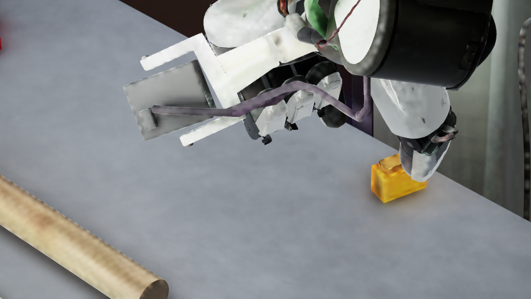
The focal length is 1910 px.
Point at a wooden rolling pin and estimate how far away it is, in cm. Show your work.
Pixel: (91, 256)
Opposite edges: (58, 263), (81, 227)
Size in pixels = √((81 - 58)² + (263 - 227)²) = 43 px
Actual size ≈ 2.6 cm
Depth = focal length × actual size / size in pixels = 1910 × 2.6 / 43 = 115.5 cm
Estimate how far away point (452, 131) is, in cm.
109.1
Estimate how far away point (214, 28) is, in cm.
108.4
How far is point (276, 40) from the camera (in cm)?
100.4
